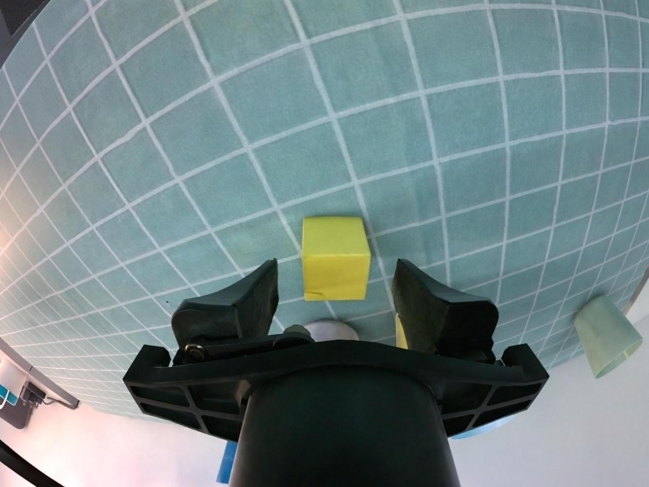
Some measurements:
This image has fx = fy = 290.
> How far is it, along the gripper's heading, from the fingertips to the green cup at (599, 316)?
2.8cm
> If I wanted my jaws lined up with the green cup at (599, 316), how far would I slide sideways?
30.4cm to the right
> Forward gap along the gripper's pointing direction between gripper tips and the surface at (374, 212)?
2.5cm
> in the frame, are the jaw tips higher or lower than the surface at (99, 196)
Lower
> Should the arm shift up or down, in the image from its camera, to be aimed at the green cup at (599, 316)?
Down
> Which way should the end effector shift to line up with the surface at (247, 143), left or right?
Left
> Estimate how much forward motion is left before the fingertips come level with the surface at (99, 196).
1.8cm
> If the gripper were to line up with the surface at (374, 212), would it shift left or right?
Right
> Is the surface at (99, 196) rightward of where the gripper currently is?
No
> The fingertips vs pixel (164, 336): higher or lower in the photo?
Higher
